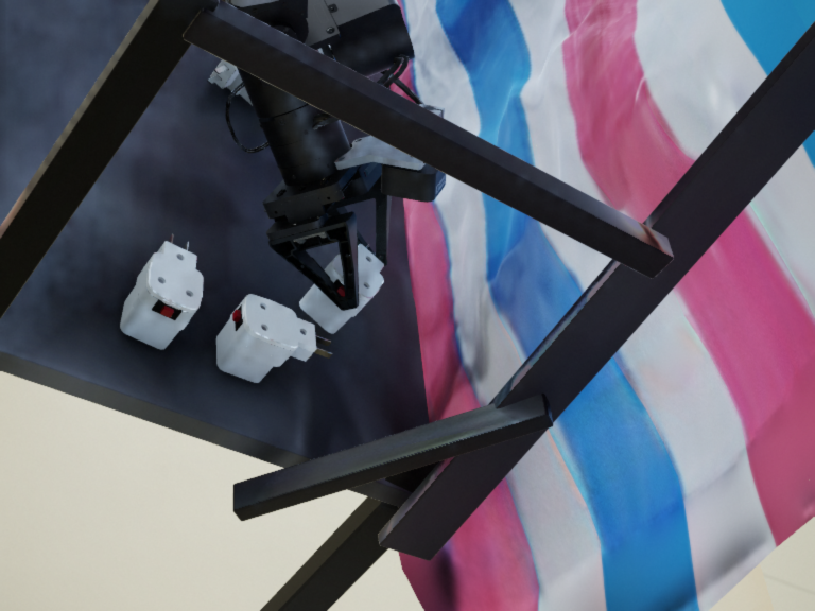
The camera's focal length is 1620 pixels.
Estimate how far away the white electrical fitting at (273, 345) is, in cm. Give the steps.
Actual span ≈ 5.9 cm
Edge pixels: (250, 381), (294, 314)
Apparent span = √((294 - 250)² + (381 - 314)²) = 80 px
Distance = focal length × actual span / apparent span = 1620 × 5.9 / 80 = 119.5 cm
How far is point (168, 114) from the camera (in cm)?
136.1
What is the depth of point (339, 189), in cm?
119.3
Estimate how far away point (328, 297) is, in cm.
124.0
